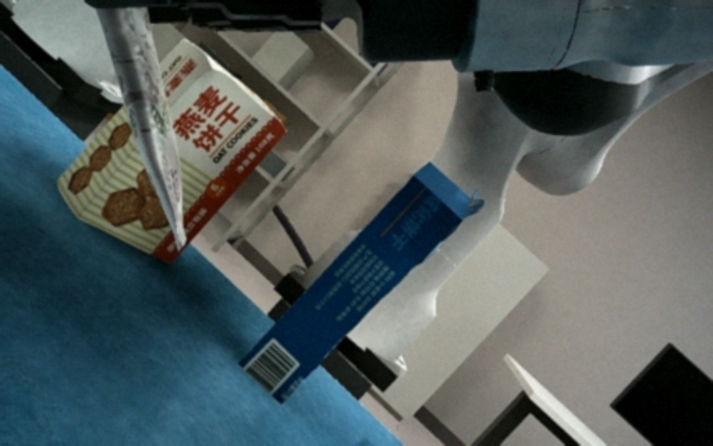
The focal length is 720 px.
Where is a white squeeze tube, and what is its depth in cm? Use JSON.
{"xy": [149, 120], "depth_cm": 33.1}
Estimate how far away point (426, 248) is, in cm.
51.5
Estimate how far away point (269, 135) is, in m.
0.58
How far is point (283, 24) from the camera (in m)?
0.36
